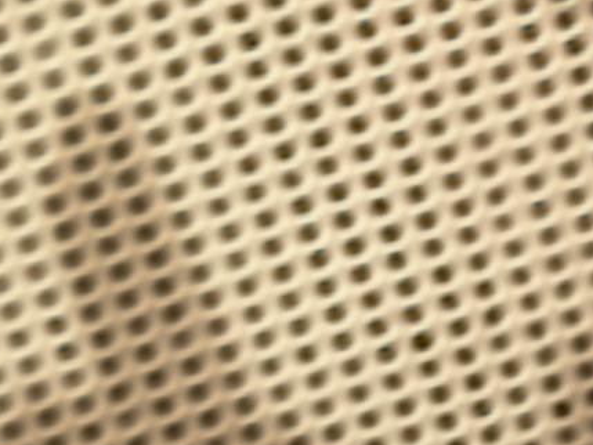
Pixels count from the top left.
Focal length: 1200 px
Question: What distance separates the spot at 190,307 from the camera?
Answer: Approximately 16.6cm.

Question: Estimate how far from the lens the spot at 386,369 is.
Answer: Approximately 16.9cm.

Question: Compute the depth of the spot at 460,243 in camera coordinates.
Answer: Approximately 16.8cm.

